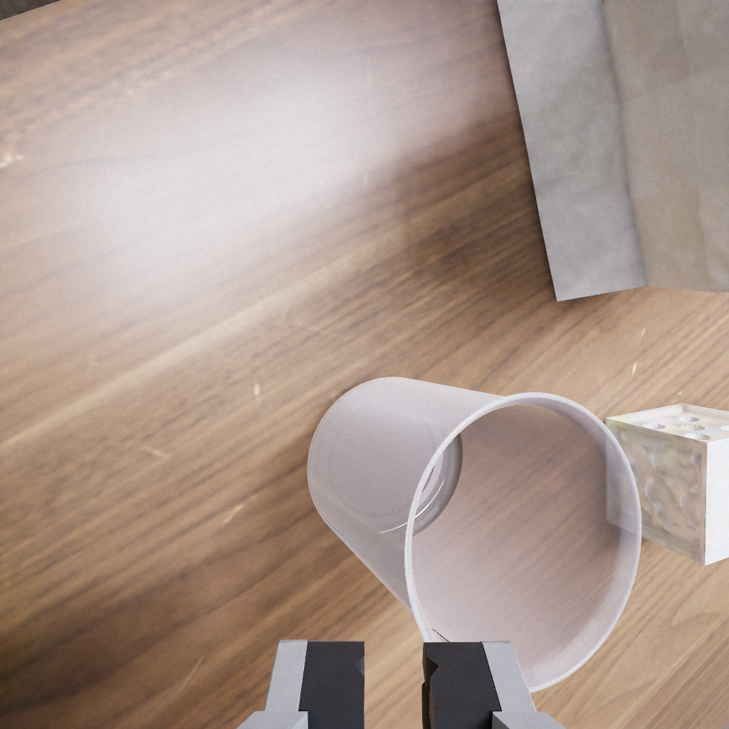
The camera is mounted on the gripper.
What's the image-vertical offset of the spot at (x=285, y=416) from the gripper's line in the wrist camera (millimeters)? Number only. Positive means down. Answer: -8
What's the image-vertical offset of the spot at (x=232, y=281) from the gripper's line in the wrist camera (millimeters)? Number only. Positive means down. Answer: -58
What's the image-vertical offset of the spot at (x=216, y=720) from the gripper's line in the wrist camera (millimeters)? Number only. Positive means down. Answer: +104
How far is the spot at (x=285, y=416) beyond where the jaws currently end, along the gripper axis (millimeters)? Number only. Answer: 121
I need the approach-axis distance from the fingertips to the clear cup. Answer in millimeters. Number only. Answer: 138
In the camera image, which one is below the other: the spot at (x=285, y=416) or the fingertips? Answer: the fingertips
